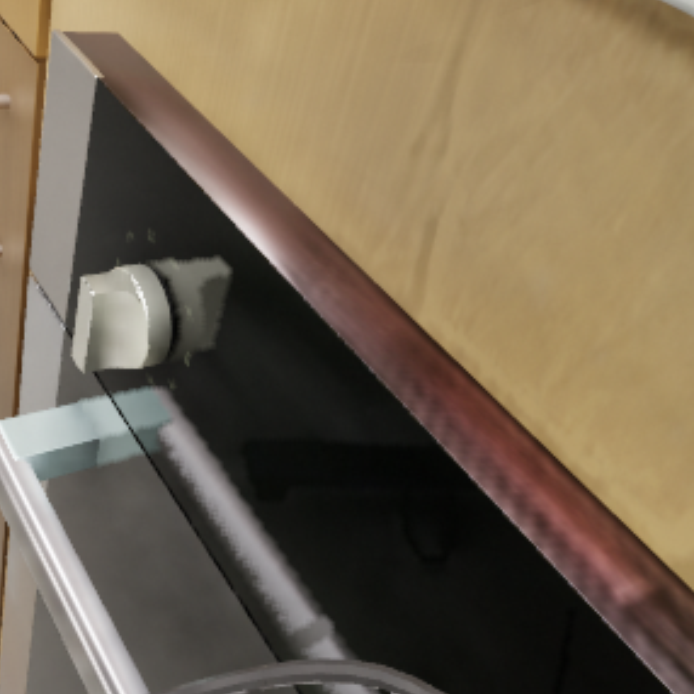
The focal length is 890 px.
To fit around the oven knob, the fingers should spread 4 cm.
